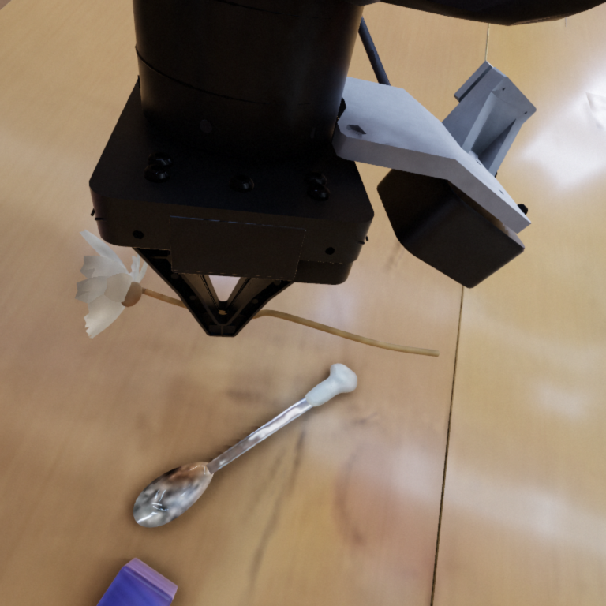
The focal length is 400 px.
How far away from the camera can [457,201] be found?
0.12 metres

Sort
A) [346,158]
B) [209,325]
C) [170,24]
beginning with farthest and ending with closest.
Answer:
[209,325] > [346,158] > [170,24]

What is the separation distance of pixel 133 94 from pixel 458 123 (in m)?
0.11

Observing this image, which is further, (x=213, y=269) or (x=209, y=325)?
(x=209, y=325)

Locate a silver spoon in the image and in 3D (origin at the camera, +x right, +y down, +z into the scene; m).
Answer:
(153, 499), at (-0.080, 0.105, 0.217)

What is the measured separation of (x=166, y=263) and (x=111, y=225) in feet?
0.21

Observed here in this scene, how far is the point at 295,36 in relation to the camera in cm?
8.7

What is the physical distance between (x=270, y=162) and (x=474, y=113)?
0.266 ft

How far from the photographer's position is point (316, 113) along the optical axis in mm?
104

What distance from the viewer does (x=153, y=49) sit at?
93 millimetres

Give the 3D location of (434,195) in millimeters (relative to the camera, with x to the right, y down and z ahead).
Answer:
(41, -33, 125)

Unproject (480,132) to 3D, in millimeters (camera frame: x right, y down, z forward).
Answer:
(65, -62, 148)

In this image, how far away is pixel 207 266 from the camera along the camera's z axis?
10.0 centimetres

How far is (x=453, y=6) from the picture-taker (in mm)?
64

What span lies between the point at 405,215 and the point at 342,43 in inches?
2.17

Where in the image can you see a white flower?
(105,293)

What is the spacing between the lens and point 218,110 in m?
0.10

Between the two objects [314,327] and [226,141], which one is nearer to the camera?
[226,141]

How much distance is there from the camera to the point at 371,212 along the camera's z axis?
100 mm
